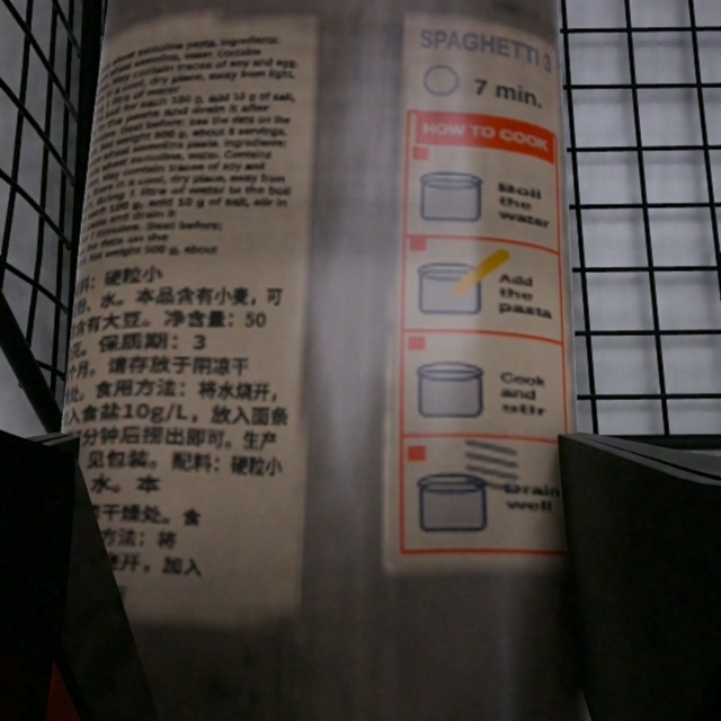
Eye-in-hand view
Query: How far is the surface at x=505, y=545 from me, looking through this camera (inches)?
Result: 4.4 inches
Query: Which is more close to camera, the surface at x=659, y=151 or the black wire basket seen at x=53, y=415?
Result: the black wire basket seen at x=53, y=415
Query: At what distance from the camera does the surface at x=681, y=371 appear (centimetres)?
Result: 16.0 centimetres
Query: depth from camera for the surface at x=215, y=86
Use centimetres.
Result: 12.6 centimetres
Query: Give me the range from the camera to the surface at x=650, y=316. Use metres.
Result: 0.162 metres
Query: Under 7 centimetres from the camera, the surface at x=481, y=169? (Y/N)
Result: N
